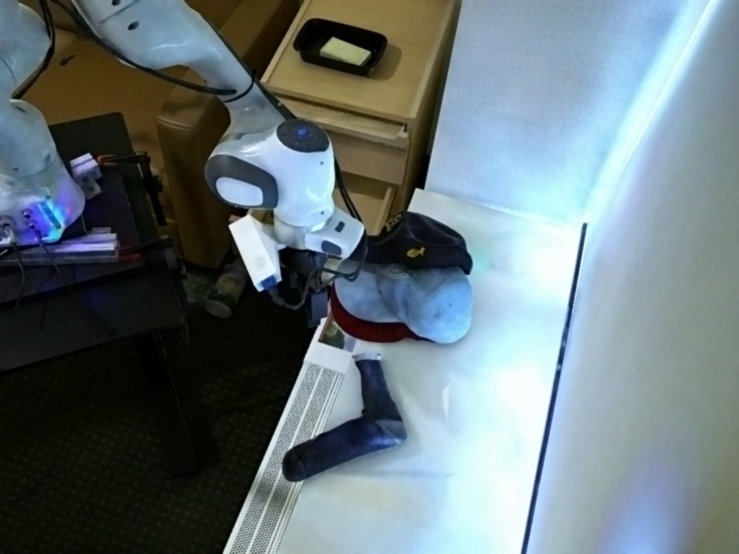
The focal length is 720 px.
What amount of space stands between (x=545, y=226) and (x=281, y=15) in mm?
1056

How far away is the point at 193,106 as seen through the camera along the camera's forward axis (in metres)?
1.745

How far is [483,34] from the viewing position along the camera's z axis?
3.924 feet

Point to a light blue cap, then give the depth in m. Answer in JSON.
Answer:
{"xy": [445, 293], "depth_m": 1.237}

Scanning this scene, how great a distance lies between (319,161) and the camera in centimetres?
94.6

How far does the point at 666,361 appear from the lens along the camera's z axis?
720 mm

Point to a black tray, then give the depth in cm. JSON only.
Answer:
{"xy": [314, 27], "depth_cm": 185.6}

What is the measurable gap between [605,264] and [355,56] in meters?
0.923

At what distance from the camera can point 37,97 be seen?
207.6 cm

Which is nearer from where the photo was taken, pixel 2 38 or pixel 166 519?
pixel 2 38

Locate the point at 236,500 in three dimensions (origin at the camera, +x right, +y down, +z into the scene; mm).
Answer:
(-353, 594, 1896)

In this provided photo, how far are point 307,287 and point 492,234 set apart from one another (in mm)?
566

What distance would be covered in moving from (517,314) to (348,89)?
29.64 inches

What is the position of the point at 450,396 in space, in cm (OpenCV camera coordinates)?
(14.2, 20.9, 125.2)

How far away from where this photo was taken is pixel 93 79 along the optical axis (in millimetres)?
2133

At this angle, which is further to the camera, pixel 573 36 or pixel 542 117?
pixel 542 117

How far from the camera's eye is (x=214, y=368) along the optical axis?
6.925 ft

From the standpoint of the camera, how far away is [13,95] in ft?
6.908

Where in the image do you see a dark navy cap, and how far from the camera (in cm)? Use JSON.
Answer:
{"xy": [421, 239], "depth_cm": 130.3}

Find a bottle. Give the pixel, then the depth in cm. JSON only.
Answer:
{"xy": [234, 274], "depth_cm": 221.7}

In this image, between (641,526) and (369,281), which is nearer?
(641,526)

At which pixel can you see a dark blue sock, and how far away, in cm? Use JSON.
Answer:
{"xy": [305, 464], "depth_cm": 112.7}
